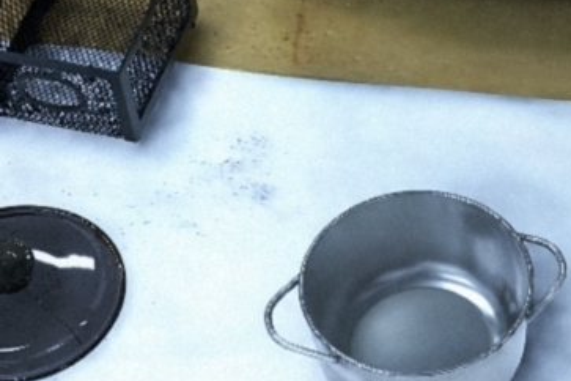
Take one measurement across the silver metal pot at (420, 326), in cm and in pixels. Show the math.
True size: about 12.7 cm
Edge pixels: (310, 246), (520, 361)
Size in pixels = sqrt((520 - 310)^2 + (361 - 246)^2) = 239 px
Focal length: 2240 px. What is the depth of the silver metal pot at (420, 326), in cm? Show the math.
Distance = focal length * true size / size in pixels = 2240 * 12.7 / 239 = 119.0 cm
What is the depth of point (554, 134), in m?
1.292
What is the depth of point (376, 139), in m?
1.300
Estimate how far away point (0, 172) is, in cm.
129.9
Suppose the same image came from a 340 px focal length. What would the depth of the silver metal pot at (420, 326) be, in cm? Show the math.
Distance = focal length * true size / size in pixels = 340 * 12.7 / 239 = 18.1 cm
